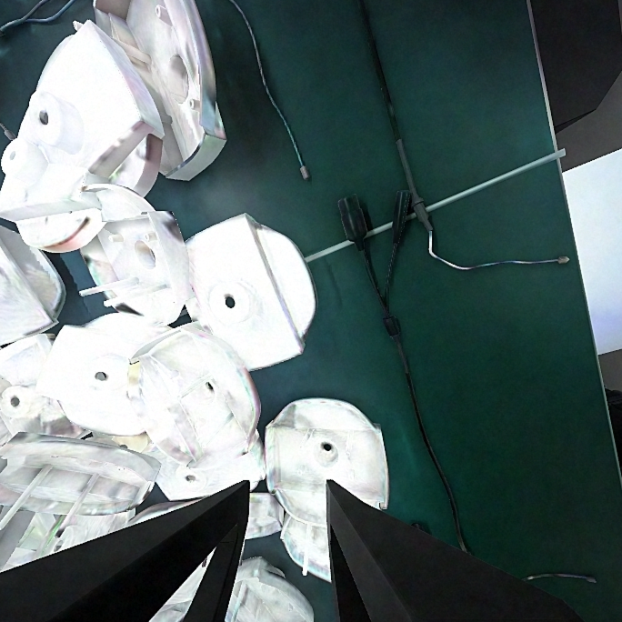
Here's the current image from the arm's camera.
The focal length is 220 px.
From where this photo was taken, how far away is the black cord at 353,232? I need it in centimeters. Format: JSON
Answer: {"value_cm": 16.6}
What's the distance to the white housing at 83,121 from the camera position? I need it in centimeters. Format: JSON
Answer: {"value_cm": 14.1}
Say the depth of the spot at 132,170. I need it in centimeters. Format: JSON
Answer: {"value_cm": 15.3}
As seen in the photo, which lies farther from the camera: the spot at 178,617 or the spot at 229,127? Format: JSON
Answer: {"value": "spot at 178,617"}
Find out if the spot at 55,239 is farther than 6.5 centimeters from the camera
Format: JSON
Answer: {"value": true}
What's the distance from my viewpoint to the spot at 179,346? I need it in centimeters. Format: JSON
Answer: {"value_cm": 17.6}
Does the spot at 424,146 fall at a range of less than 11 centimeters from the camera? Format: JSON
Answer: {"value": false}
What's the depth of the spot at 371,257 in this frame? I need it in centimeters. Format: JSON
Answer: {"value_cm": 18.3}
